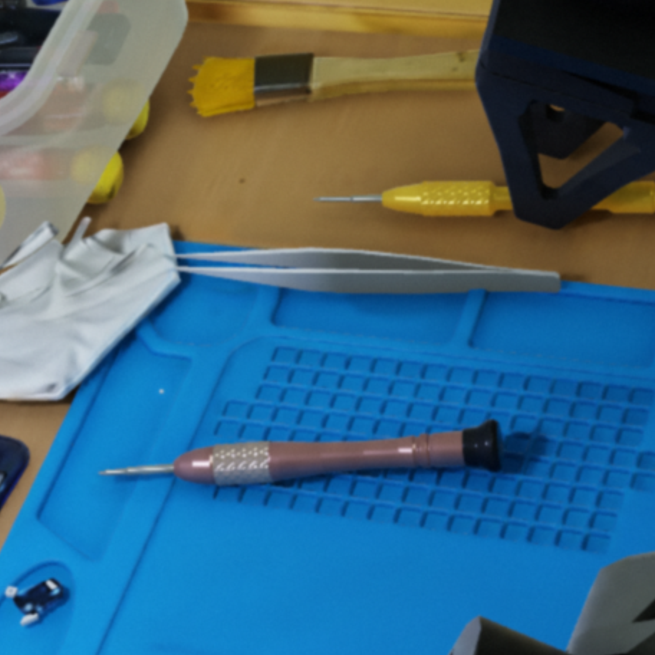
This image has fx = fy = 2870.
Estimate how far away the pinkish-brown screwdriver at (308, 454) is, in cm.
82.2
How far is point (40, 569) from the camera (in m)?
0.812
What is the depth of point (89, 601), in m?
0.796
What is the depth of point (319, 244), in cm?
89.1
